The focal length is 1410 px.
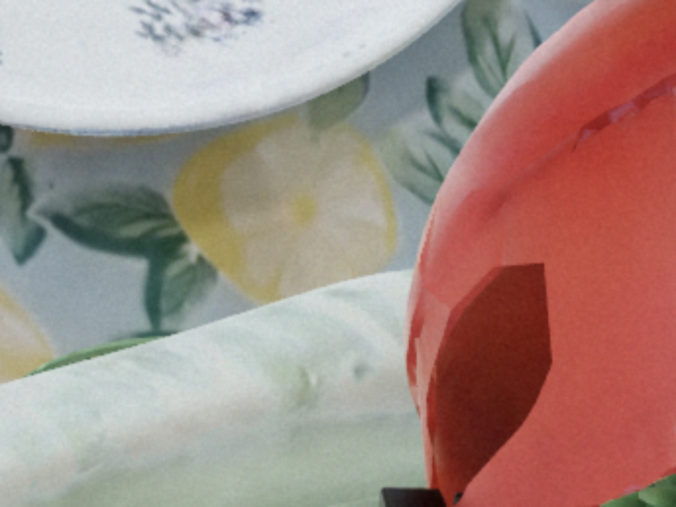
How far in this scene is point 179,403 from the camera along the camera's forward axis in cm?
25.1

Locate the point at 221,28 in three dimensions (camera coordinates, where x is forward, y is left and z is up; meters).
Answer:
(0.479, 0.040, 0.076)

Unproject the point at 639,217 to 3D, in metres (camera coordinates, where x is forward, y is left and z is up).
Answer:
(0.143, -0.030, 0.004)

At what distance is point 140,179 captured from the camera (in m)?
0.49

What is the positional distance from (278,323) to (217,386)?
2.2 cm

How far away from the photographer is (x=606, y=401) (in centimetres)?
13.5

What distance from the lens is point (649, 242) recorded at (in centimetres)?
14.0

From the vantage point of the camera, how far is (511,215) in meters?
0.16

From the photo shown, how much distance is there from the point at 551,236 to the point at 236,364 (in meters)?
0.12

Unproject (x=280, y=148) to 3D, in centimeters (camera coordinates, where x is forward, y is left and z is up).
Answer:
(50.9, 2.1, 3.8)

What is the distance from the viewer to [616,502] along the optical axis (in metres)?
0.19

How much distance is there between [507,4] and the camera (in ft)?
1.78

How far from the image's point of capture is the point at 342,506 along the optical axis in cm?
34.9

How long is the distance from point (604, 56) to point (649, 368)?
0.04 metres

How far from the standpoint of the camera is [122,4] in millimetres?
483
